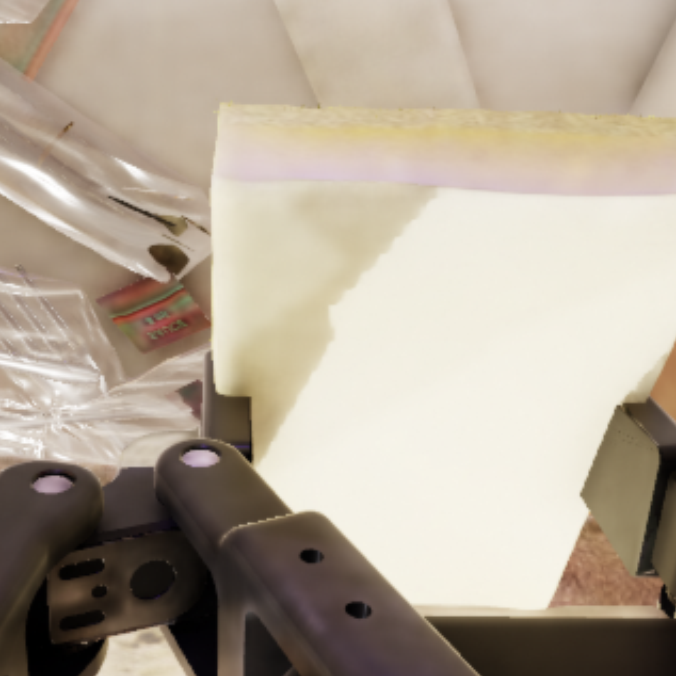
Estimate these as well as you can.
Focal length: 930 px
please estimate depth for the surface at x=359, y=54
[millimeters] 267
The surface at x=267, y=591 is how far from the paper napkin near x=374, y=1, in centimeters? 20.4
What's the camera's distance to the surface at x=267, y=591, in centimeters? 9.0
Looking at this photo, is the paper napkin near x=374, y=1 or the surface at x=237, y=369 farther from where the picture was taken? paper napkin near x=374, y=1
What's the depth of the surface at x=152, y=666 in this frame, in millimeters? 250
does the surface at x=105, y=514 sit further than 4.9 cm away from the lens yes
